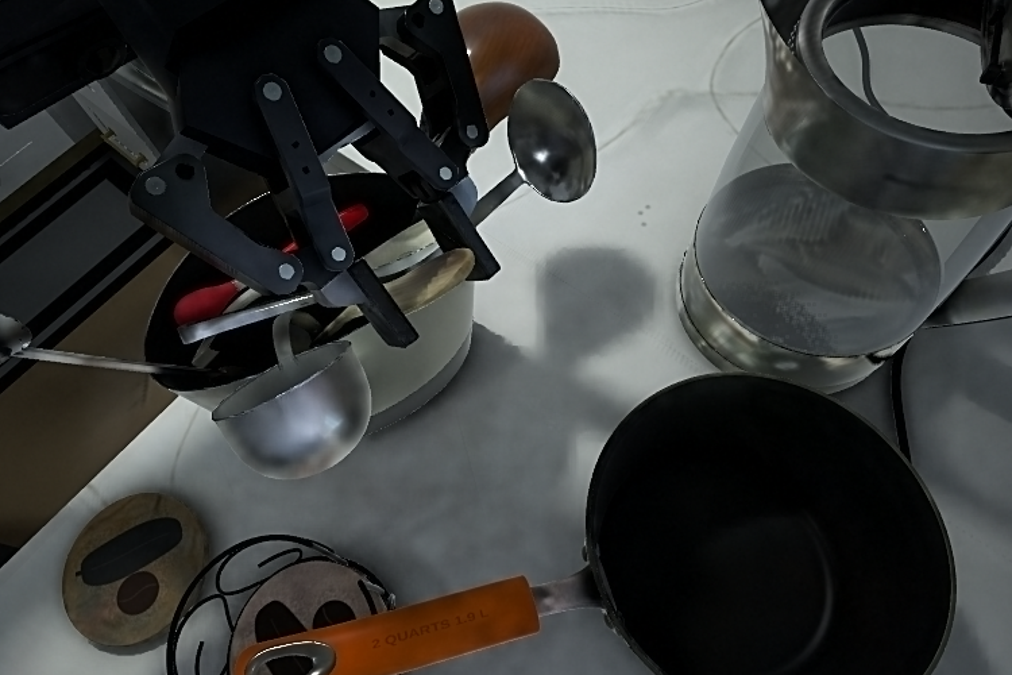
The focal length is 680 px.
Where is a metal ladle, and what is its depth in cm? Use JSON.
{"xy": [313, 423], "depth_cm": 27.0}
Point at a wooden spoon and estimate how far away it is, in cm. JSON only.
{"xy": [413, 297], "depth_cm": 25.4}
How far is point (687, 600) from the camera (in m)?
0.424
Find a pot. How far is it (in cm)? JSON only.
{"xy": [763, 562], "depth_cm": 42.9}
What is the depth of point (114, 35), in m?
0.277
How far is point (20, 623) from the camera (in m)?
0.469
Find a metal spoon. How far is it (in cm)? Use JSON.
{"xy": [567, 135], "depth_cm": 34.9}
